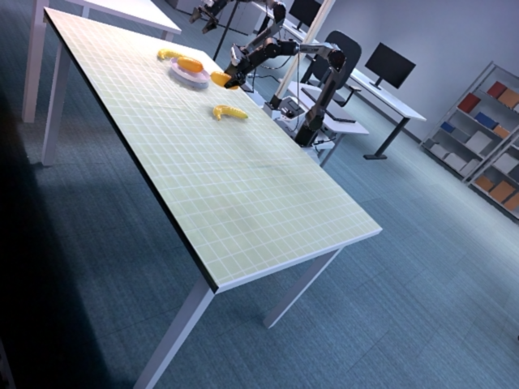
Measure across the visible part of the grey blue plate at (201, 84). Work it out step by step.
Real size ~ 17.5 cm
Edges: (169, 72), (208, 87)
Size in pixels = sqrt((208 - 169)**2 + (87 - 72)**2) = 42 px
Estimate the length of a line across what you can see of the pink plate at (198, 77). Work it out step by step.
Real size ~ 18.3 cm
Edges: (170, 62), (209, 79)
Size in pixels = sqrt((209 - 170)**2 + (79 - 62)**2) = 43 px
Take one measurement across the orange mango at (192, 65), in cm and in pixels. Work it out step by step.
Real size ~ 11.3 cm
Edges: (178, 58), (202, 70)
Size in pixels = sqrt((202 - 178)**2 + (70 - 58)**2) = 27 px
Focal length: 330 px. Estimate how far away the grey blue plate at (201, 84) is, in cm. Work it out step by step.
Distance from the camera = focal length * real size / size in pixels = 330 * 17.5 / 42 = 137.5 cm
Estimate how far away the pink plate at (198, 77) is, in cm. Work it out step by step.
Distance from the camera = focal length * real size / size in pixels = 330 * 18.3 / 43 = 140.4 cm
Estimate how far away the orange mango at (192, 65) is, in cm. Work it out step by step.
Distance from the camera = focal length * real size / size in pixels = 330 * 11.3 / 27 = 138.1 cm
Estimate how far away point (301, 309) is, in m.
1.813
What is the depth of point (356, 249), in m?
2.561
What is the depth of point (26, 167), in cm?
166.9
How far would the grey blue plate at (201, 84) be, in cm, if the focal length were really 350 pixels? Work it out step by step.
Distance from the camera = focal length * real size / size in pixels = 350 * 17.5 / 42 = 145.8 cm
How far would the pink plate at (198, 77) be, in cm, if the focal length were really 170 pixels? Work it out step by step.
Distance from the camera = focal length * real size / size in pixels = 170 * 18.3 / 43 = 72.3 cm
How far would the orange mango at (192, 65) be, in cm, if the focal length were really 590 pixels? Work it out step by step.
Distance from the camera = focal length * real size / size in pixels = 590 * 11.3 / 27 = 246.9 cm
